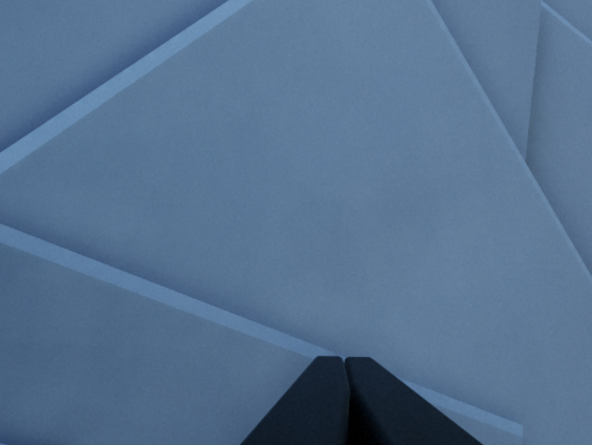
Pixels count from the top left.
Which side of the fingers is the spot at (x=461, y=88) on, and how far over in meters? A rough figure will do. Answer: About 0.04 m right.
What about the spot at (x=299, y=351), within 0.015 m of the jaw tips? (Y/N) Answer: N
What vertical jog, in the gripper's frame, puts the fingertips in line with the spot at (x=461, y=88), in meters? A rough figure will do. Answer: Move the gripper 0.04 m up.
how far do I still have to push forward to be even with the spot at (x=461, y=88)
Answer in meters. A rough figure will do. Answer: About 0.08 m.
